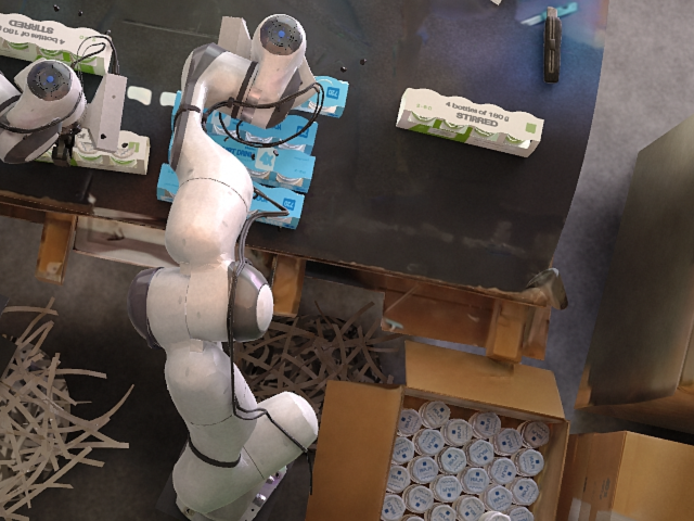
Question: Need to know the nearer one: the spot at pixel (303,337) or the spot at pixel (386,328).
Answer: spot at pixel (386,328)

Question: Is the spot at pixel (8,360) out past 6 m from the camera?
Answer: nope

Question: Compute the depth of the yoghurt bottle pack at (425,115) in camera coordinates. I need it in m.
Answer: 2.58

